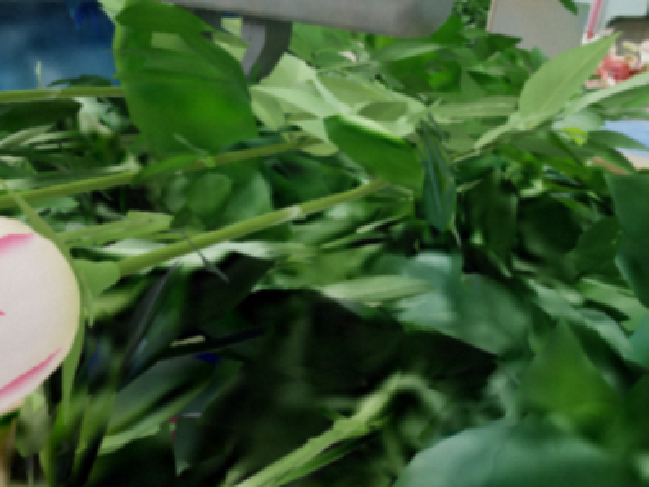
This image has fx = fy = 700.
nearest to cam (pixel (281,81)|pixel (33,48)) = pixel (281,81)
pixel (508,195) depth from viewpoint (cm) = 33.7
farther one between pixel (59,268) and pixel (403,374) = pixel (403,374)
